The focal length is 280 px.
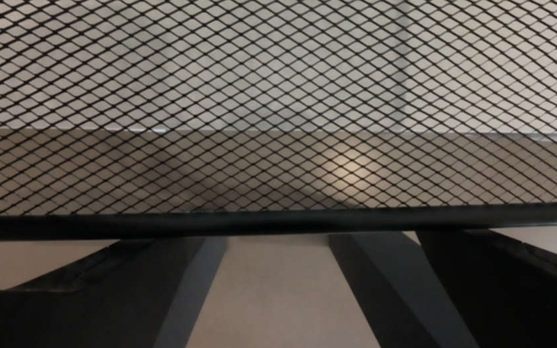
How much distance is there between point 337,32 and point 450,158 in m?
0.96

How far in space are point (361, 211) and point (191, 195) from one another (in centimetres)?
92.9

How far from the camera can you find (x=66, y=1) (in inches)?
6.43

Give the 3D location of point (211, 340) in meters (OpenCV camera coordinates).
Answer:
(-0.240, 0.602, 1.020)

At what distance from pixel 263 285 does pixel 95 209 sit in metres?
0.63

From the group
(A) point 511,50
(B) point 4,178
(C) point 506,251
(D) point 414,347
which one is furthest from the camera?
(B) point 4,178

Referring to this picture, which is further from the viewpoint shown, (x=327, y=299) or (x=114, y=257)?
(x=327, y=299)

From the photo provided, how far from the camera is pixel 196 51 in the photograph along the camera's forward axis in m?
0.17

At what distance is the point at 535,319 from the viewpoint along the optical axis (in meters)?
0.06

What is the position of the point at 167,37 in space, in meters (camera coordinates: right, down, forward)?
(-0.067, -0.082, 0.167)

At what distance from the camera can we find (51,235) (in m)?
0.07

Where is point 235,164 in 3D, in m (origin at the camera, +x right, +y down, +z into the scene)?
(-0.145, -0.034, 0.936)

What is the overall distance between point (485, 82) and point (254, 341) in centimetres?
110.3

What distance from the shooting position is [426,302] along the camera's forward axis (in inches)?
16.29

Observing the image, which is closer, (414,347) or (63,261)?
(414,347)

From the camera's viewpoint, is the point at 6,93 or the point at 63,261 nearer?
the point at 6,93

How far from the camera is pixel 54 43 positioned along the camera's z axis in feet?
0.55

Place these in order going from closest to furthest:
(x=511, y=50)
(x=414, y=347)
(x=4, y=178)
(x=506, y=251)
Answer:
(x=506, y=251) < (x=511, y=50) < (x=414, y=347) < (x=4, y=178)

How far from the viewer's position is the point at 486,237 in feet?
0.25

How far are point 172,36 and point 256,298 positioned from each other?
0.99 metres

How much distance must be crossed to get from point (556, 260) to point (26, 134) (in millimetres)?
1227

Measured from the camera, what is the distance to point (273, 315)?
1012 millimetres

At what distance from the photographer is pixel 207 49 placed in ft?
0.55
